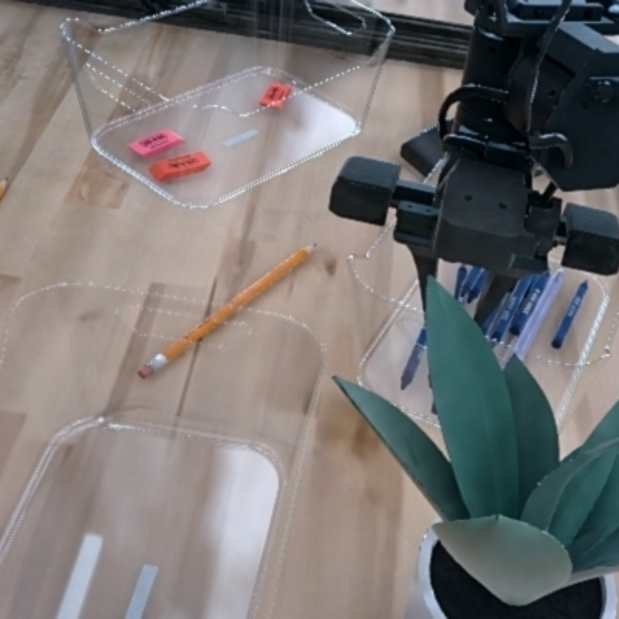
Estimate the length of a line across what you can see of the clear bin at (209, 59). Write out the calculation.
Physical span: about 25.0 cm
Edges: (83, 120), (377, 80)
Apparent span = sqrt((377 - 83)^2 + (120 - 80)^2) = 297 px
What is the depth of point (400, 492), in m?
0.569
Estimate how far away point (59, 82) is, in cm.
85.0
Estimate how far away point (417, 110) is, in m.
0.922
